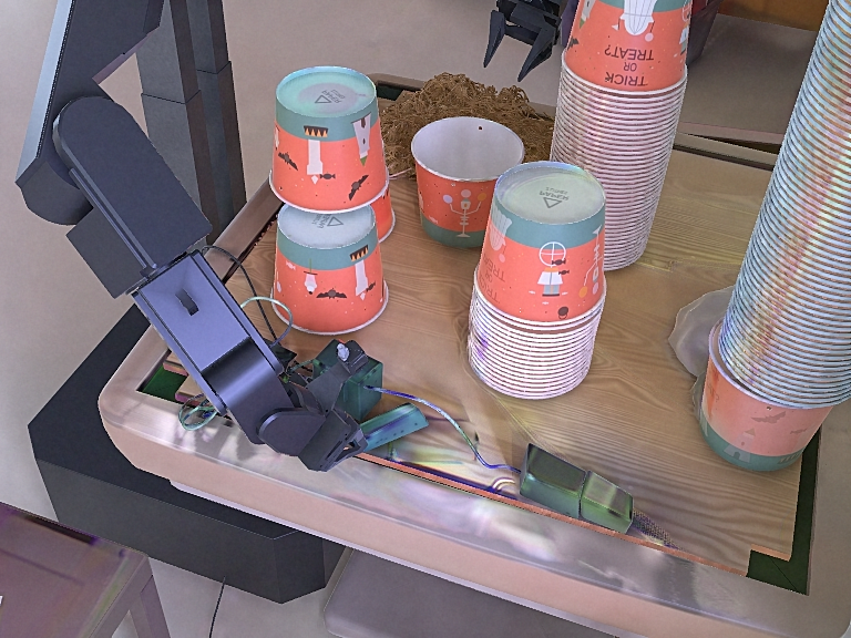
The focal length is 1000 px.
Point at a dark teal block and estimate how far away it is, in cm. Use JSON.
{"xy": [395, 420], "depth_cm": 120.2}
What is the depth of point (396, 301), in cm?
139.8
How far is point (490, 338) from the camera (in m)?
1.232
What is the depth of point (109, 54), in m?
0.954
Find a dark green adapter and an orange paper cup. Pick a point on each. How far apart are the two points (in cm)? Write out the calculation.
Dark green adapter: pixel (540, 485), depth ≈ 112.7 cm
Orange paper cup: pixel (337, 137), depth ≈ 125.5 cm
Gap in the image plane ≈ 48.2 cm
Depth gap = 125.5 - 112.7 = 12.8 cm
Total distance = √(gap in the image plane² + depth gap²) = √(48.2² + 12.8²) = 49.9 cm
